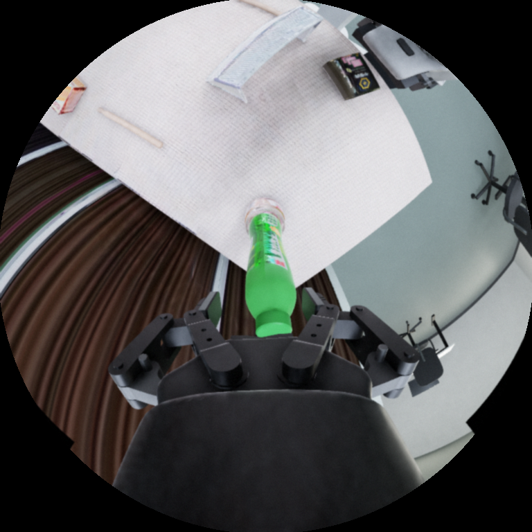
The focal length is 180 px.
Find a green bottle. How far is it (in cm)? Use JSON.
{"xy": [276, 282], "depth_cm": 20.8}
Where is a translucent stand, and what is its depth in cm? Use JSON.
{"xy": [235, 73], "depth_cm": 15.0}
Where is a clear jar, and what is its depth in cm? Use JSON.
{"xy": [260, 203], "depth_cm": 36.5}
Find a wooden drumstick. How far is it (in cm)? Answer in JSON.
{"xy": [127, 125], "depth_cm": 23.6}
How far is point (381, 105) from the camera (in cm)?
24.3
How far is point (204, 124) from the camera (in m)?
0.282
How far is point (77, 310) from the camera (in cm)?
18.6
